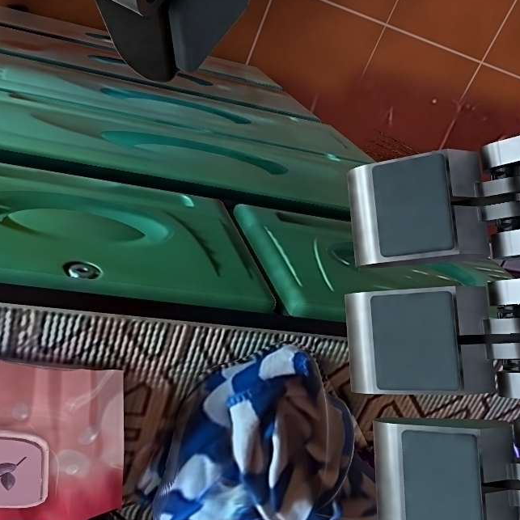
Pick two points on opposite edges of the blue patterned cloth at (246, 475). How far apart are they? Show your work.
Real span ≈ 16.6 cm
Opposite edges: (152, 512), (361, 431)
Apparent span = √((361 − 152)² + (512 − 431)²) = 224 px
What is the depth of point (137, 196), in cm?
51.1
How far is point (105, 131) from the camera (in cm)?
65.1
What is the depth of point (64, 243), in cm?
40.6
